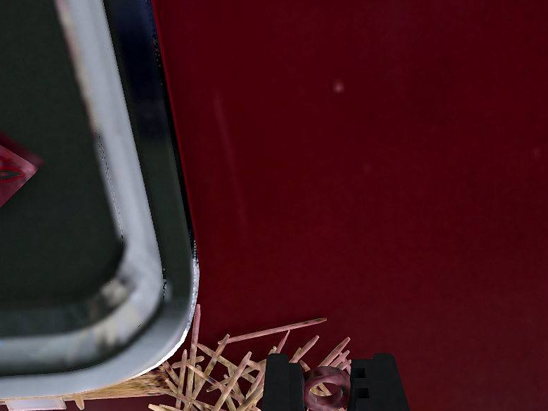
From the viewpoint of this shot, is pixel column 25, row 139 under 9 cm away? nope
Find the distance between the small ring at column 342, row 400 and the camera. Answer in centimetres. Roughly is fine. Estimated at 10 cm.
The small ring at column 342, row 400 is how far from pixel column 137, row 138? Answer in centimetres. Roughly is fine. Close to 6 cm.
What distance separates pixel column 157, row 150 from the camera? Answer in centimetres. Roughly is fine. It's roughly 11 cm from the lens.
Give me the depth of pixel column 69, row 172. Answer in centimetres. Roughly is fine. 13 cm.
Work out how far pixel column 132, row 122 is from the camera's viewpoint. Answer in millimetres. I'd estimate 110 mm.
